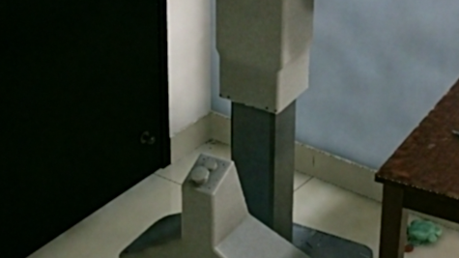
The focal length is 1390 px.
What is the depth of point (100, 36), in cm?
398.3
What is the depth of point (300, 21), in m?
3.24
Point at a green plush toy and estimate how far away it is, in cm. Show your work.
Pixel: (431, 231)
Edge pixels: (408, 235), (436, 238)
Size in the image = √((436 − 408)² + (238 − 235)²) = 28 px
Physical size ≈ 8.3 cm
Depth = focal length × physical size ÷ size in the image = 1390 × 8.3 ÷ 28 = 412.0 cm
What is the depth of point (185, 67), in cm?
439.0
